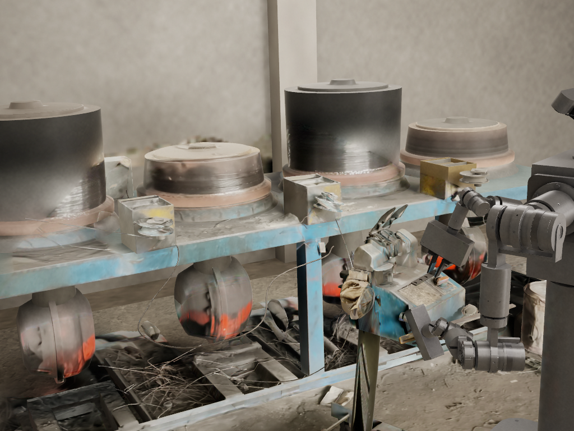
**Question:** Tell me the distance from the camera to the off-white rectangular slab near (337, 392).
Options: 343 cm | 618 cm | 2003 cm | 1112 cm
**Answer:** 343 cm

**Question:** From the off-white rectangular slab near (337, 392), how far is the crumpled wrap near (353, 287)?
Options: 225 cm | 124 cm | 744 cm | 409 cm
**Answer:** 124 cm

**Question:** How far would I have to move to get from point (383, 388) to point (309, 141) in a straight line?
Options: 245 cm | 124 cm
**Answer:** 124 cm

